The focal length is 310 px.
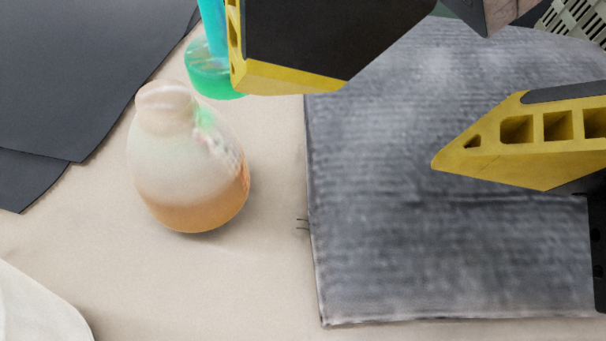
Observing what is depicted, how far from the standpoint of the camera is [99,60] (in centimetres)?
26.5

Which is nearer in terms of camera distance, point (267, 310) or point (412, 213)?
point (267, 310)

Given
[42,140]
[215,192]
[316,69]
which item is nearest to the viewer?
[316,69]

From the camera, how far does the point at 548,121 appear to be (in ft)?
0.376

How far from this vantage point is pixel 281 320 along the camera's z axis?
0.177 meters

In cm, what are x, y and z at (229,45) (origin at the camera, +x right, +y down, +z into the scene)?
(-2.4, -4.1, 10.2)

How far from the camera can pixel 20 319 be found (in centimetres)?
10.0

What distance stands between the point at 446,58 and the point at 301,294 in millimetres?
262

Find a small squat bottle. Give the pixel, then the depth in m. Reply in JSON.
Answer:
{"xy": [165, 143], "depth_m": 0.143}

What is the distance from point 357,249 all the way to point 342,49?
0.138m

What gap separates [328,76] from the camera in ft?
0.320

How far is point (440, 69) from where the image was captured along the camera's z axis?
296 mm

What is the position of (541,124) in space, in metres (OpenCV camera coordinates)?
(0.084, -0.016, 0.109)

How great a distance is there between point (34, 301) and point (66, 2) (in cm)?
31.4

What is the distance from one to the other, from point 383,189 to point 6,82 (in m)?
0.303

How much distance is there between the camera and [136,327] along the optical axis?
0.553 feet

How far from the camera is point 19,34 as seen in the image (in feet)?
0.901

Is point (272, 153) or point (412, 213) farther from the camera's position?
point (272, 153)
